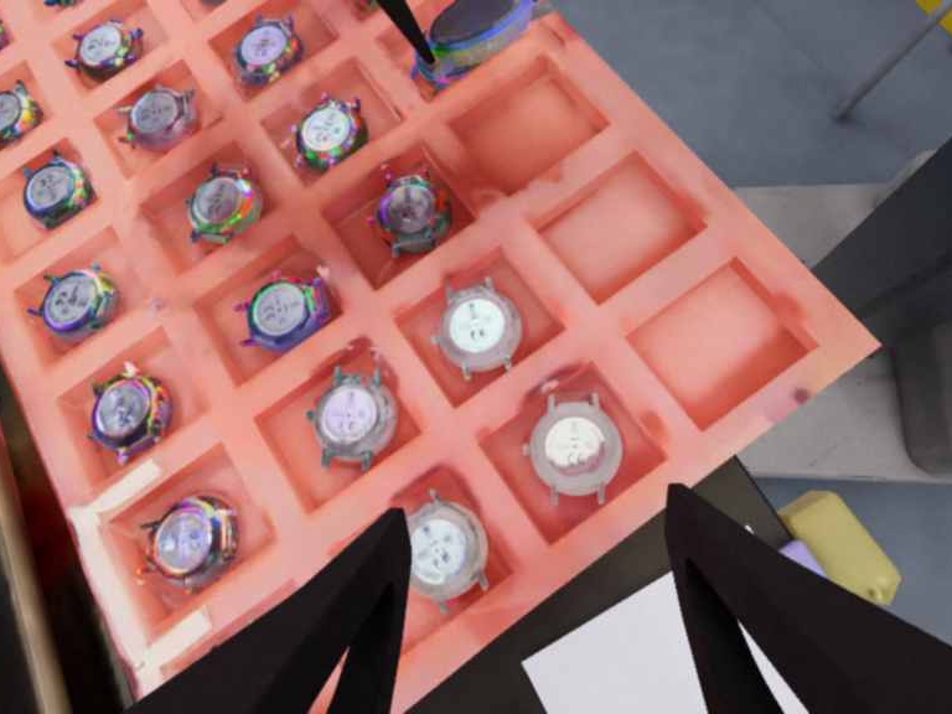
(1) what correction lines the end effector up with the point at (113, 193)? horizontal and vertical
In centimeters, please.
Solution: 24.0cm to the left, then 3.1cm up
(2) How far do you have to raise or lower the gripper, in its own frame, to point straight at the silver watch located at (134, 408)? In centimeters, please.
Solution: 6.2cm down
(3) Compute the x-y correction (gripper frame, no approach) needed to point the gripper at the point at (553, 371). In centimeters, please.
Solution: 1.3cm to the right, then 3.5cm down
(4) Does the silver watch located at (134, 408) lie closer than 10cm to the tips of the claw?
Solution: no
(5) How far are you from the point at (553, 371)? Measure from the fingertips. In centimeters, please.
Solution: 13.7cm
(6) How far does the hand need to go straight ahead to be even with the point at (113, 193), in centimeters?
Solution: 22.8cm
